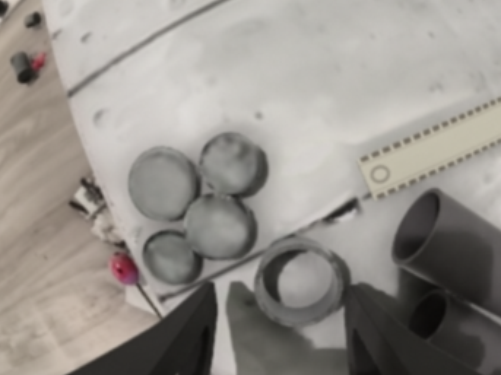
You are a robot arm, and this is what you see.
Input: Would a ruler show the grey ring coupling located at x=301, y=320 as wider than 12 mm? Yes or no?
Output: Yes.
Input: Report the point-to-point distance between the long flat beige strip located at x=475, y=124 and the grey ring coupling located at x=301, y=320.
Output: 100 mm.
Input: Tell me the distance from the camera to the grey ring coupling located at x=301, y=320.
Output: 104 mm.
Input: From where this photo was taken, how far away is the grey pipe cap located at x=222, y=234?
Output: 110 mm.
Input: Along the viewing direction, how far away is the long flat beige strip located at x=475, y=124?
Output: 115 mm.
